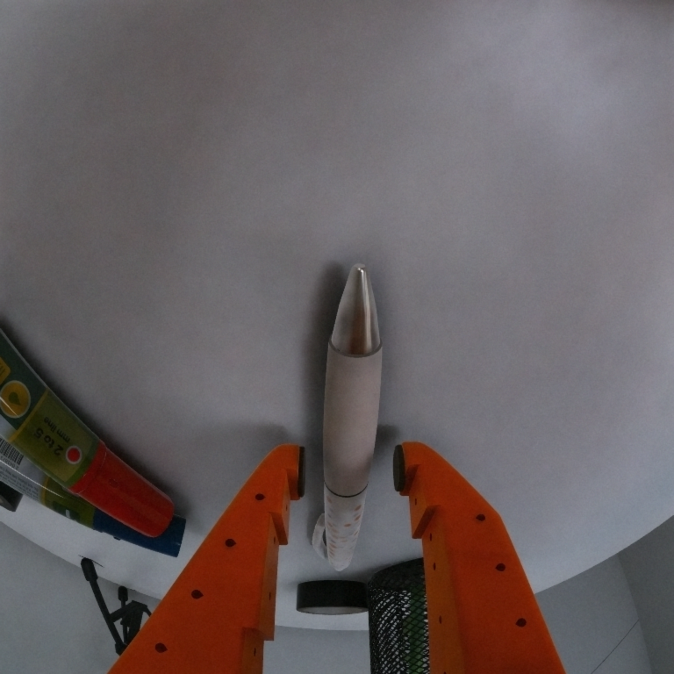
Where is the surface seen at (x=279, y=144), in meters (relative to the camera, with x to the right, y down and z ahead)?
(-0.008, -0.027, 0.041)

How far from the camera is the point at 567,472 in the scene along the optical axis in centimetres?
9.7

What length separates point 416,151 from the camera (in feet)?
0.135

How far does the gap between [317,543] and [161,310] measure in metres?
0.102

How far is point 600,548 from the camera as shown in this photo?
0.739 feet

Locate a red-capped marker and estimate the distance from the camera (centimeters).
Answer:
[53, 439], 6.0 centimeters

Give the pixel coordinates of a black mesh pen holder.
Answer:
(397,580)

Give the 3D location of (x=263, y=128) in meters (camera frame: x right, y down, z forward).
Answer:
(-0.010, -0.029, 0.039)

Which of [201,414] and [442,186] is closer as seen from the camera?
[442,186]

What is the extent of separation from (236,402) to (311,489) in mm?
41

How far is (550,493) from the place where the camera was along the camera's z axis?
0.107 meters

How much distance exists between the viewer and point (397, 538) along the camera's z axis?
0.392 feet

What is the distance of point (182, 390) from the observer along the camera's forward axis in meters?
0.068

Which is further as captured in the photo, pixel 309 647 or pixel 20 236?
pixel 309 647

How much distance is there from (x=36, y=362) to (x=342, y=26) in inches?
4.01

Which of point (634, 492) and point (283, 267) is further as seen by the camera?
point (634, 492)

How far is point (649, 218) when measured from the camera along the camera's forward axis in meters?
0.043

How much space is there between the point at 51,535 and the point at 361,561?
304mm

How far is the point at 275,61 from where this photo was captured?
0.033 meters
